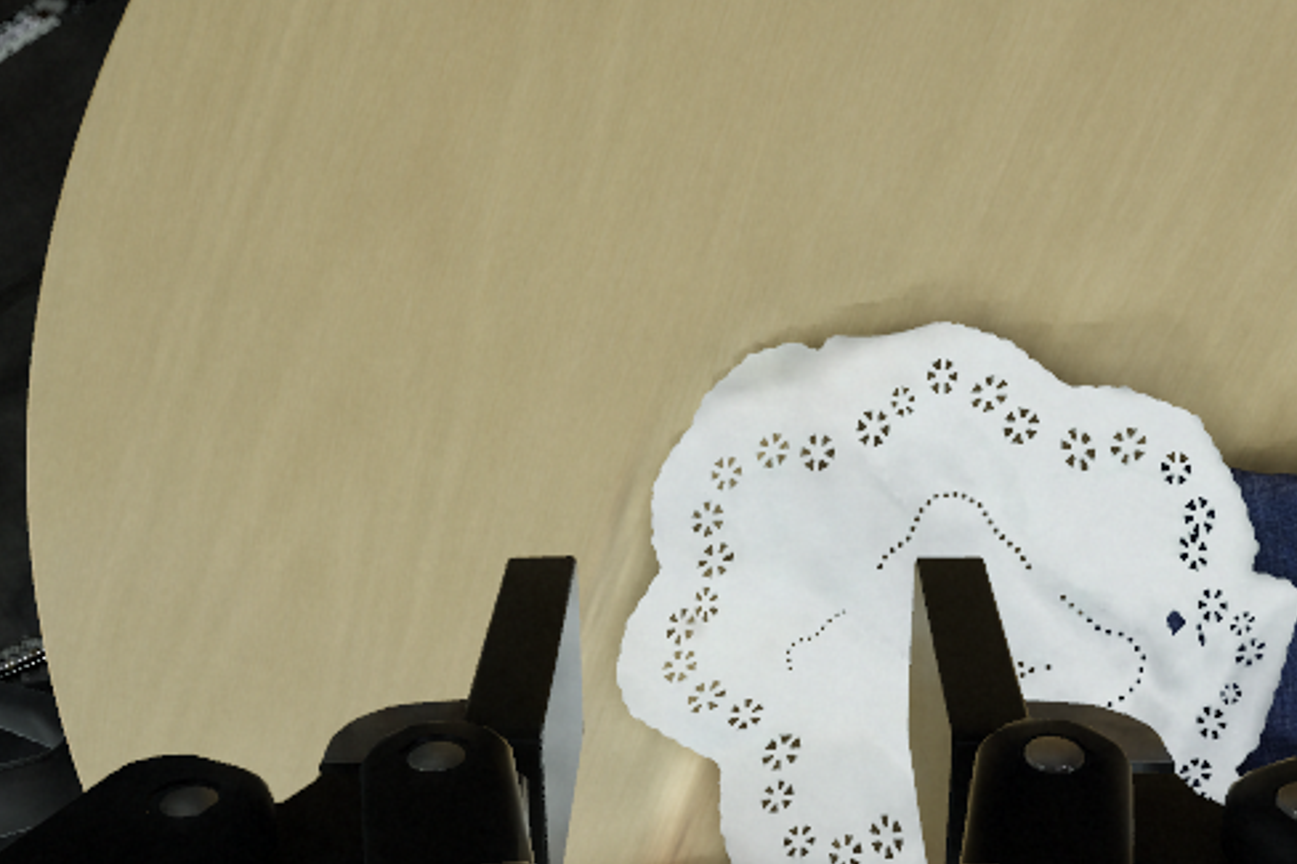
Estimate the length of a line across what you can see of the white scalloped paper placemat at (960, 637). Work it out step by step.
True size: about 21.9 cm
Edge pixels: (656, 549), (1265, 726)
Size in the image = sqrt((1265 - 656)^2 + (726 - 549)^2) = 634 px
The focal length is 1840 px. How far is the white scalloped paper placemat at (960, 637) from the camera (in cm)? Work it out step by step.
Depth = focal length * true size / size in the image = 1840 * 21.9 / 634 = 63.6 cm
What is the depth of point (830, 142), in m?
0.570
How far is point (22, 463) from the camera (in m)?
1.461
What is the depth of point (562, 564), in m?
0.182
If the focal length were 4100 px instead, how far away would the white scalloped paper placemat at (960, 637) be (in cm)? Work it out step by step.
Depth = focal length * true size / size in the image = 4100 * 21.9 / 634 = 141.6 cm
